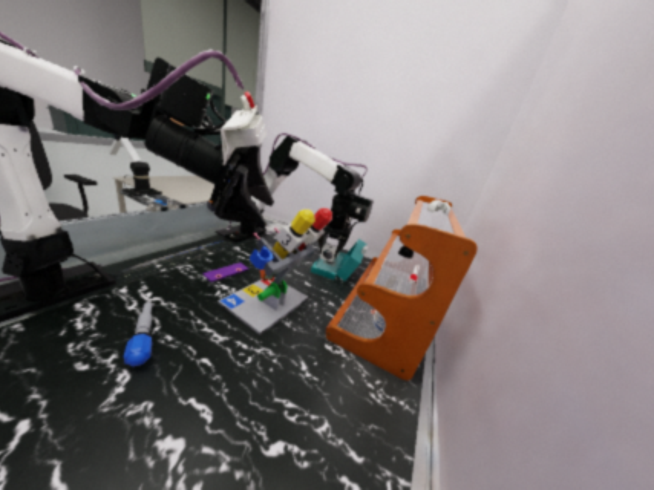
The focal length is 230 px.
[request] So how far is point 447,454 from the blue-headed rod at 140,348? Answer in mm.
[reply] 514 mm.
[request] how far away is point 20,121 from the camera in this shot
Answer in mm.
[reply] 326 mm.
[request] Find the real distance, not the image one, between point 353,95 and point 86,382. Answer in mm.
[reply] 1155 mm.
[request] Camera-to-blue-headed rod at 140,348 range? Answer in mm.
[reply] 352 mm.
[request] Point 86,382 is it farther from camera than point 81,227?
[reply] No.
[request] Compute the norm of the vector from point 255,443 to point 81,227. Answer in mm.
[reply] 961 mm.
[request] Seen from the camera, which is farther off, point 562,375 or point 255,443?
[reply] Point 255,443.
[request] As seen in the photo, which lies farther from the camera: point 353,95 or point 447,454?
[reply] Point 353,95.
